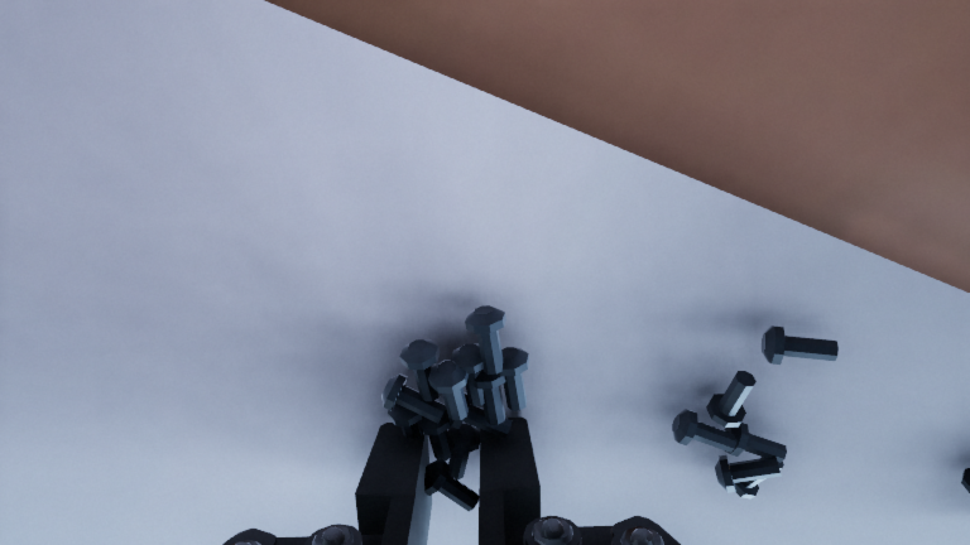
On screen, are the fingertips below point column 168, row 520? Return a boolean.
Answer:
False
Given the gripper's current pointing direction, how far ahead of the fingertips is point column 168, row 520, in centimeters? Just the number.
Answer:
0.7
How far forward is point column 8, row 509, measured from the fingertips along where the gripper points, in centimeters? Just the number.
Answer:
0.6
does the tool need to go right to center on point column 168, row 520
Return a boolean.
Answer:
False
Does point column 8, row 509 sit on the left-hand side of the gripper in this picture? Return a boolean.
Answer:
True
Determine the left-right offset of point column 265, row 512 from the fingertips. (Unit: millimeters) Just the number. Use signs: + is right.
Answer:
-35
